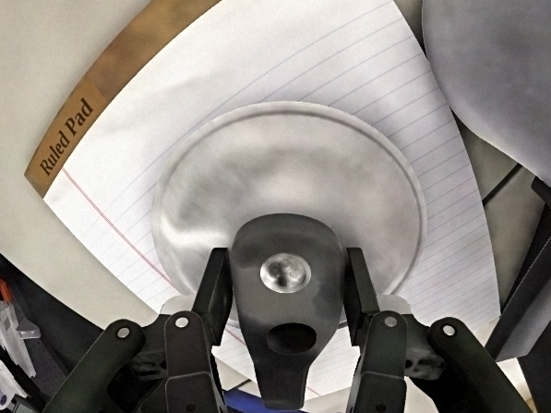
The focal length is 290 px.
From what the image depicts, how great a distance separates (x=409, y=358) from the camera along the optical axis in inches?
2.92

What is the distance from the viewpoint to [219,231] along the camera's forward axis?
11.8 cm

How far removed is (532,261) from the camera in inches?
5.75

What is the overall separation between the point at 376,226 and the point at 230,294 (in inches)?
2.59

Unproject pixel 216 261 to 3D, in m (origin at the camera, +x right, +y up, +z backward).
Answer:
(-0.023, -0.021, -0.109)

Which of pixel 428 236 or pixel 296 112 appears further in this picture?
pixel 428 236

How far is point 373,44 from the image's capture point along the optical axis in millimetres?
104

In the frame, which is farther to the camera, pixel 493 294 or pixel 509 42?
pixel 493 294

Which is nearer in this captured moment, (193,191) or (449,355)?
(449,355)

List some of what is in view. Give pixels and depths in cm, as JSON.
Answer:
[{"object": "pot lid", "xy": [241, 182], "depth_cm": 10.7}]

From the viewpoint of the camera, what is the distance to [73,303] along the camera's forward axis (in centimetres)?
20.0

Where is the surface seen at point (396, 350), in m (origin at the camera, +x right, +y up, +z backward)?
(0.033, -0.039, -0.068)

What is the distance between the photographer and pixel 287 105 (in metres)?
0.10

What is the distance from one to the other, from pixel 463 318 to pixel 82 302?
30.9 cm

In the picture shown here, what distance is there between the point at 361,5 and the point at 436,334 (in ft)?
0.41

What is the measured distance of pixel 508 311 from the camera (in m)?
0.09

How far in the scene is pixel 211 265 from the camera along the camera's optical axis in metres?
0.11

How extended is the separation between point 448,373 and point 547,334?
0.415 ft
